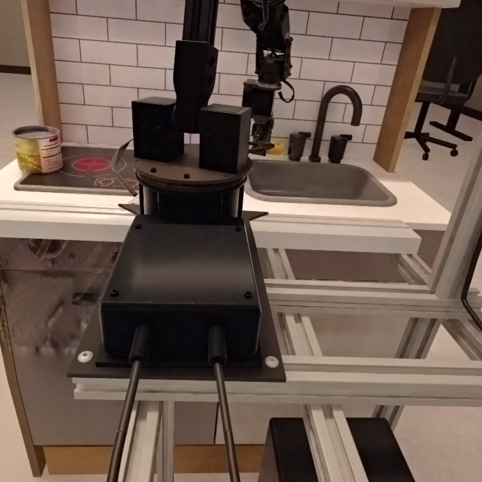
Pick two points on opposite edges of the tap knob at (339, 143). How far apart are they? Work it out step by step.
True size ≈ 4.8 cm
Edge pixels: (337, 160), (341, 134)
Size in pixels = sqrt((341 - 337)^2 + (160 - 134)^2) = 26 px
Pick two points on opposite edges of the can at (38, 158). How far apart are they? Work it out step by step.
True size ≈ 5.1 cm
Edge pixels: (37, 139), (39, 173)
Size in pixels = sqrt((39 - 37)^2 + (173 - 139)^2) = 34 px
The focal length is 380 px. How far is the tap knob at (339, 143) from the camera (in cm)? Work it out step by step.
Distance from the camera = focal length * true size / size in pixels = 380 * 4.8 / 26 = 70.2 cm
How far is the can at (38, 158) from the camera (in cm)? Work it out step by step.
Distance from the camera = focal length * true size / size in pixels = 380 * 5.1 / 34 = 57.0 cm
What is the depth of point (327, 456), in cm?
20.2
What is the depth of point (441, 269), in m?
0.314
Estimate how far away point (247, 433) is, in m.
0.728
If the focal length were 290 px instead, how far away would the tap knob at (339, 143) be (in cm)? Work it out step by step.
Distance from the camera = focal length * true size / size in pixels = 290 * 4.8 / 26 = 53.5 cm
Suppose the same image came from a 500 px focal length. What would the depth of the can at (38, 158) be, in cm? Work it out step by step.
Distance from the camera = focal length * true size / size in pixels = 500 * 5.1 / 34 = 75.0 cm
